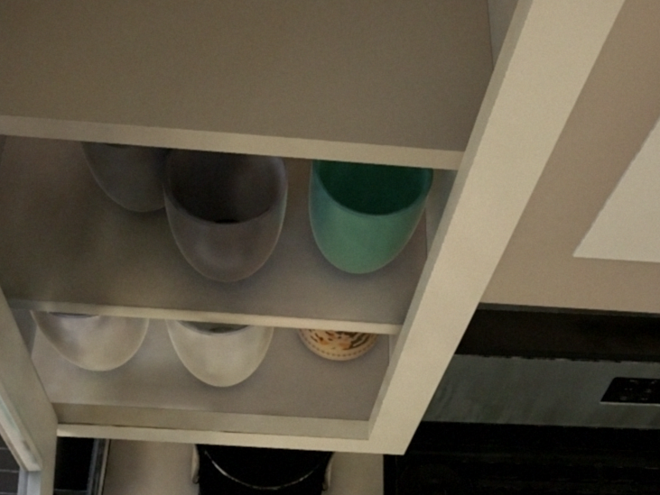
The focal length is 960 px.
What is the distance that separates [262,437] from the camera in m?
0.888

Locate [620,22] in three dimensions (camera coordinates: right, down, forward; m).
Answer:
(0.128, -0.099, 0.424)

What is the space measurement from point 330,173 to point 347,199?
0.039 m

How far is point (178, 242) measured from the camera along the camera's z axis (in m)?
0.676

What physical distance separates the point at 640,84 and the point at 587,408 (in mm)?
911

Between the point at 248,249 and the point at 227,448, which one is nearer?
the point at 248,249

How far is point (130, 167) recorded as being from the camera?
669mm

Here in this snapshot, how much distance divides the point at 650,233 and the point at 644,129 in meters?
0.102

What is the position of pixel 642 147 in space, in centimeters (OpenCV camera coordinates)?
(16.2, -5.2, 50.0)

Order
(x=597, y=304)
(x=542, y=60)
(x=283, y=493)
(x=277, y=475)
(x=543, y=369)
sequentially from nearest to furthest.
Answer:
(x=542, y=60), (x=597, y=304), (x=277, y=475), (x=543, y=369), (x=283, y=493)

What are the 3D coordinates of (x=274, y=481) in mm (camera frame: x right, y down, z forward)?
(-62, 261, 1068)

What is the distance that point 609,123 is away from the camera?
486mm

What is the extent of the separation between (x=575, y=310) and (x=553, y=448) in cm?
20.8

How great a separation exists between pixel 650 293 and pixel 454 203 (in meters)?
0.178

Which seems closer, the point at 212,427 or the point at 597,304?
the point at 597,304

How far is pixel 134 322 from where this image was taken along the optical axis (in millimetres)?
812

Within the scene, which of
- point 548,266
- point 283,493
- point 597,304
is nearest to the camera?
point 548,266

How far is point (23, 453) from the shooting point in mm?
746

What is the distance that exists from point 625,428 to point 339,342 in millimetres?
626

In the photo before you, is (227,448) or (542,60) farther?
(227,448)

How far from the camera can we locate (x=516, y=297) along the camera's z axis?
649mm

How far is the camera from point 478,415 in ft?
4.285

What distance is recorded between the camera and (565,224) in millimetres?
569
